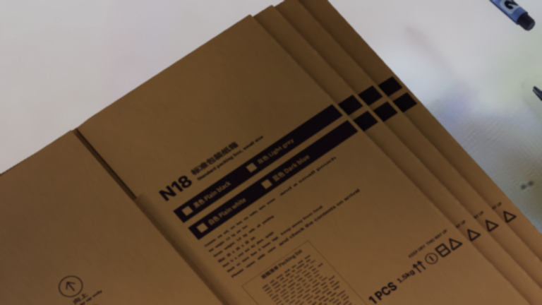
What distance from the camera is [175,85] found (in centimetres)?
198.0

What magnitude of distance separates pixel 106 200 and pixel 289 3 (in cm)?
27.7

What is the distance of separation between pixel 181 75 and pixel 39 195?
0.179 m

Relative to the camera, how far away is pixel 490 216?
6.235 feet

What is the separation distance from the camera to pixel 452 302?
1843mm

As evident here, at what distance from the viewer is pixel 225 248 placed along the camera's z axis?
6.177ft

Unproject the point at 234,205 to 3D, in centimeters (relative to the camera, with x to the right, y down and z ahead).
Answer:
(-3.2, 4.8, 190.6)

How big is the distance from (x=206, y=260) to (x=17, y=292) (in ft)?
0.551

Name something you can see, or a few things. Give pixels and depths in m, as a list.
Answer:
- blue marker pen (529, 23): 2.073 m

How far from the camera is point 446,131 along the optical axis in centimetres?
195.8

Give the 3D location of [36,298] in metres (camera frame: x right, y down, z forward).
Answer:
(-0.205, 0.127, 1.866)

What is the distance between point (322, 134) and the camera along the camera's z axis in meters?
1.942

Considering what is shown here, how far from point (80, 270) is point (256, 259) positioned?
6.12 inches

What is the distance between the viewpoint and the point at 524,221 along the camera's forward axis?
190.3cm

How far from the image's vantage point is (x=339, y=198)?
1.905 meters

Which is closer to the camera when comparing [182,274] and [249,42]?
[182,274]

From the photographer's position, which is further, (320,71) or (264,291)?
(320,71)
